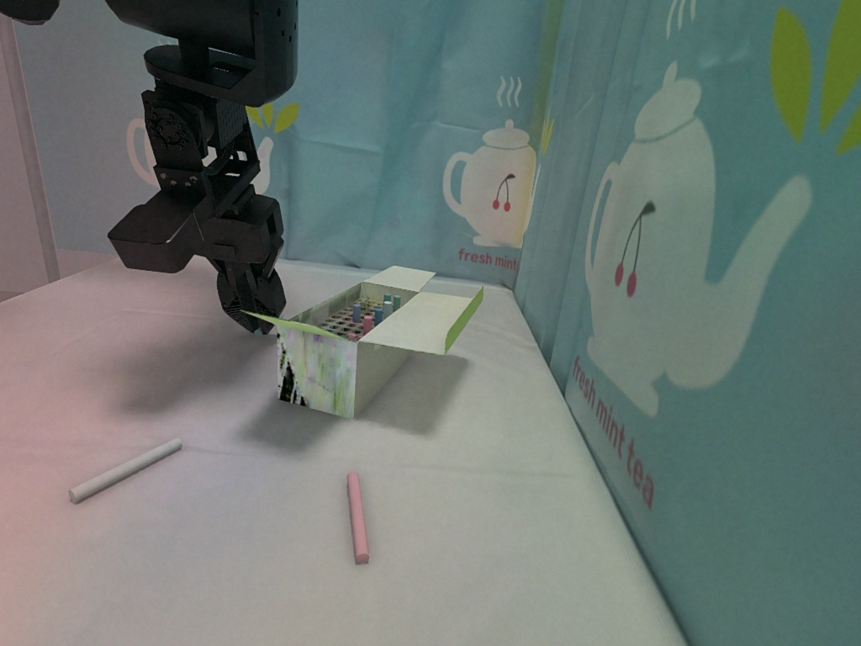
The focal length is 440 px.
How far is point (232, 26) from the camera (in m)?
0.300
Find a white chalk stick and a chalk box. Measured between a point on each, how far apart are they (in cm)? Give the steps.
White chalk stick: at (159, 453), depth ≈ 32.2 cm
Chalk box: at (336, 346), depth ≈ 37.9 cm
Offset across the image ≈ 13.8 cm
Depth offset = 37.9 − 32.2 = 5.7 cm
Distance = √(offset across the image² + depth offset²) = √(13.8² + 5.7²) = 14.9 cm
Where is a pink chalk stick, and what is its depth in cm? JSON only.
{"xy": [359, 545], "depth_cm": 26.2}
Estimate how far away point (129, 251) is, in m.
0.321
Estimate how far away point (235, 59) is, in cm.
36.9
